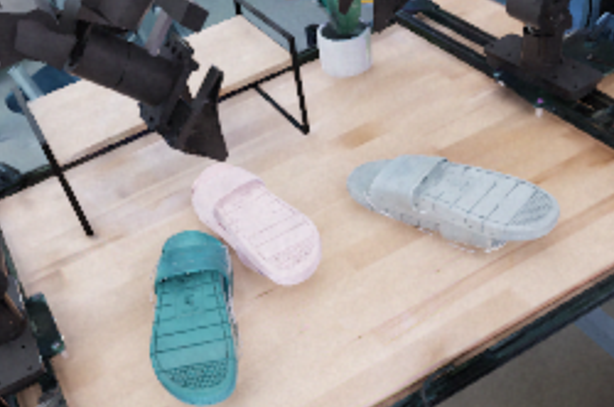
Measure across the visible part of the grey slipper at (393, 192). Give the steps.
Actual size ≈ 9.0 cm
Edges: (390, 218), (399, 157)
Apparent size = sqrt((399 - 390)^2 + (218 - 157)^2) = 62 px
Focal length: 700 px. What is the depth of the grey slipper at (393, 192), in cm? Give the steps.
Depth = focal length * actual size / apparent size = 700 * 9.0 / 62 = 101.6 cm
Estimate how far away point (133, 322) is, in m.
0.951
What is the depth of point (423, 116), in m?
1.164
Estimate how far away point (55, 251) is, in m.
1.085
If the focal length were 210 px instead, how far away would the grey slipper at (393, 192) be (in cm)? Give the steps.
Depth = focal length * actual size / apparent size = 210 * 9.0 / 62 = 30.5 cm
